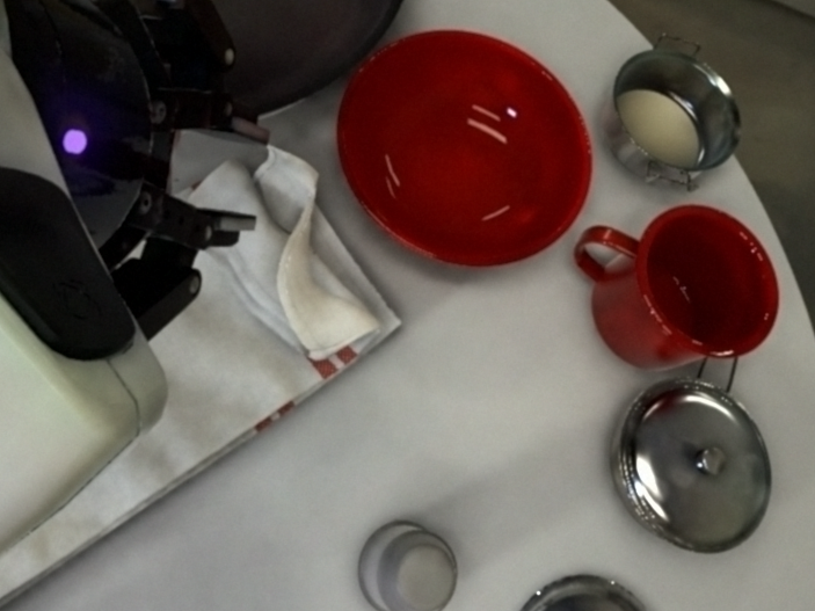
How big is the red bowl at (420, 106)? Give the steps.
Real span ≈ 16.0 cm
Opposite edges: (346, 89), (582, 207)
Span in pixels = √((582 − 346)² + (207 − 89)²) = 264 px
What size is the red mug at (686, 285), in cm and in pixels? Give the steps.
Real span ≈ 11.2 cm
Opposite edges: (591, 308), (773, 266)
Span in pixels = √((773 − 591)² + (308 − 266)²) = 187 px
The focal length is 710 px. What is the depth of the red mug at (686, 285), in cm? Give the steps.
Distance from the camera = focal length × real span ÷ span in pixels = 710 × 11.2 ÷ 187 = 42.5 cm
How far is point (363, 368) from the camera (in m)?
0.422
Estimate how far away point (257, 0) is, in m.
0.498
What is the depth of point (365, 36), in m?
0.484
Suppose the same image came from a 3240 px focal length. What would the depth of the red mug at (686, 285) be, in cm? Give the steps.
Distance from the camera = focal length × real span ÷ span in pixels = 3240 × 11.2 ÷ 187 = 194.1 cm
